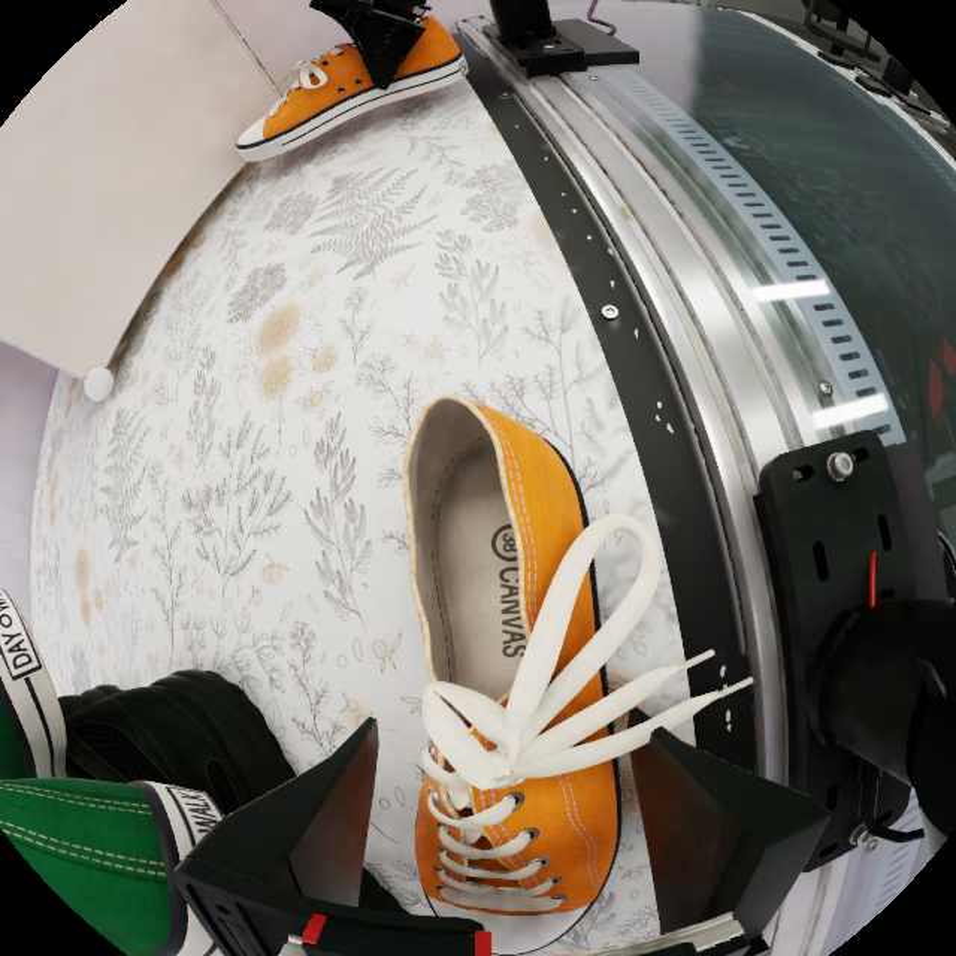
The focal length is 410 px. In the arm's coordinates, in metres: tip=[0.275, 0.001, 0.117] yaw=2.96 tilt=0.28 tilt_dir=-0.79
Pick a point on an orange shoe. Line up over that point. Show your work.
Orange shoe: pixel (499, 680)
Going straight down, the gripper lands at: (516, 731)
Error right in the picture ≈ -0.007 m
Error up in the picture ≈ 0.022 m
Picture right, in the arm's axes = (cos(yaw), sin(yaw)) = (cos(2.96), sin(2.96)) = (-0.984, 0.181)
Picture up, in the arm's axes = (-sin(yaw), cos(yaw)) = (-0.181, -0.984)
Move = error right · picture right + error up · picture up = -0.007 · (-0.984, 0.181) + 0.022 · (-0.181, -0.984) = (0.003, -0.023) m
Target = tip + move = (0.275, 0.001) + (0.003, -0.023) = (0.278, -0.022) m
Length of the move = √(0.003² + (-0.023)²) = 0.023 m
Lined up already (within 0.02 m)? 0.023 ≥ 0.02, so no
